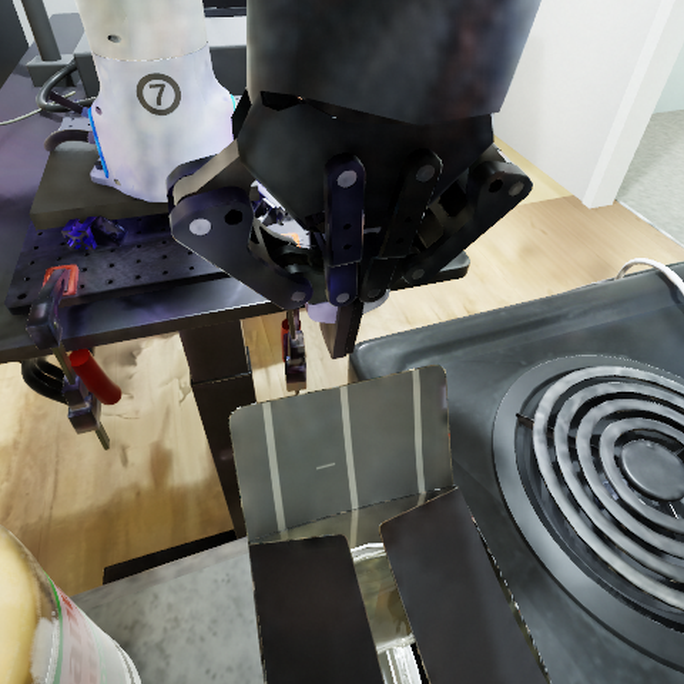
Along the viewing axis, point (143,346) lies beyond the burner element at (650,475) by 50in.
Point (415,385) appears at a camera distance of 7in.
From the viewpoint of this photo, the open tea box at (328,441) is 8in away.
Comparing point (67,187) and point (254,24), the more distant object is point (67,187).
